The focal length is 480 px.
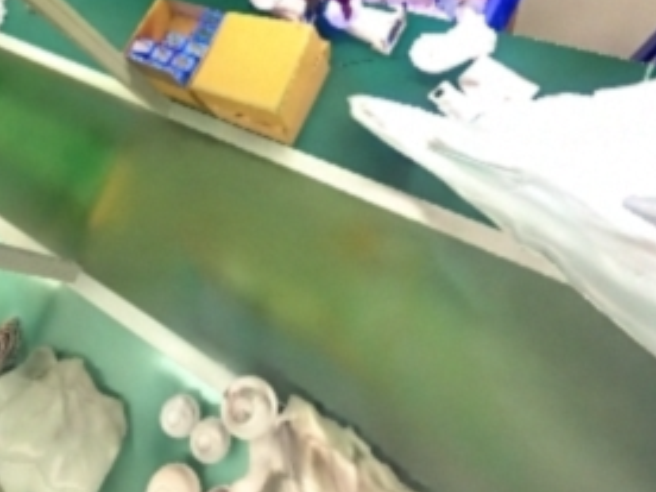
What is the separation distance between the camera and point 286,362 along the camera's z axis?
0.96m

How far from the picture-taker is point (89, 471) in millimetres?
898

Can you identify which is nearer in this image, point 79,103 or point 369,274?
point 369,274

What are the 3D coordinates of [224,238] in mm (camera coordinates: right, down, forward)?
(-233, -29, 1033)

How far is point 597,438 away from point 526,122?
51.4 cm

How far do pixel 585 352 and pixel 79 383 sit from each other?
2.967 ft

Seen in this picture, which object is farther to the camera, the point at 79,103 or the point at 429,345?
the point at 79,103

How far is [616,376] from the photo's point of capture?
863 mm

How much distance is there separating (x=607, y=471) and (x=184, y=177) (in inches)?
35.89

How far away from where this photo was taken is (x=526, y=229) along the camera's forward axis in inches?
29.07

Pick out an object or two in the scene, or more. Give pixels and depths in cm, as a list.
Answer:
- closed cardboard box (246, 65): 92.8 cm

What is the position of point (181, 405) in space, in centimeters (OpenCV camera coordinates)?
(-27.9, 27.5, 92.7)

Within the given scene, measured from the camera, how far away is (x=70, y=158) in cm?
115.9

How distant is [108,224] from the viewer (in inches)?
43.22

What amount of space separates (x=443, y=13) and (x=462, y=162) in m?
0.79

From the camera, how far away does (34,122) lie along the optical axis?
3.964 ft

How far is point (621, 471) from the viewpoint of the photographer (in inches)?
33.23

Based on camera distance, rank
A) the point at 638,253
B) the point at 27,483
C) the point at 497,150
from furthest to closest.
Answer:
the point at 27,483, the point at 497,150, the point at 638,253
